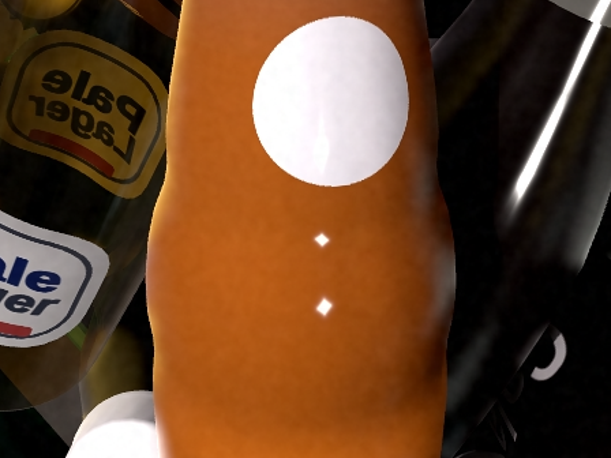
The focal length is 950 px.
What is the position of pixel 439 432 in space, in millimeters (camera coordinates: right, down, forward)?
(23, 36, 165)

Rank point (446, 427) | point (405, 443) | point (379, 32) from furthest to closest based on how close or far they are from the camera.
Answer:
point (446, 427), point (405, 443), point (379, 32)

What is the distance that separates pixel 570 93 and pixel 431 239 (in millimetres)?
44

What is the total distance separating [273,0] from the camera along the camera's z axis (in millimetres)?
121

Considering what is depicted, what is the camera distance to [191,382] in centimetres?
14.8

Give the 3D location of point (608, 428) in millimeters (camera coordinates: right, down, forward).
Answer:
(63, 42, 196)

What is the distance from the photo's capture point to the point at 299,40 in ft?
0.401

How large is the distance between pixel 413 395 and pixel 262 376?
0.087 ft

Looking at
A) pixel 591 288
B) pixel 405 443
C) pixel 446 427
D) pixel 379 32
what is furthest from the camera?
pixel 591 288

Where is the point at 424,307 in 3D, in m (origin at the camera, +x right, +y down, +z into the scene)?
(0.018, 0.012, 0.143)

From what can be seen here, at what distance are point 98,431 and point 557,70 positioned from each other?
0.119 m

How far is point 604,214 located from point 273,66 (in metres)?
0.184

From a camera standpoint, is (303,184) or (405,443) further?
(405,443)

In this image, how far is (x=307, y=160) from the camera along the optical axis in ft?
0.418

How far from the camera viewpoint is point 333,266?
0.439ft

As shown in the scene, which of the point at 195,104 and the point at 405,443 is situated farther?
the point at 405,443

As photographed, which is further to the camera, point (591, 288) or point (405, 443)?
point (591, 288)

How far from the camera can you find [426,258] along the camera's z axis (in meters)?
0.142

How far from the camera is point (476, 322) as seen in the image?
0.608ft

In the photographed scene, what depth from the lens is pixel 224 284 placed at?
0.447ft

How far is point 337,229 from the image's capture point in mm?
132

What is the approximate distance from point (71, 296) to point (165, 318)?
0.067 m
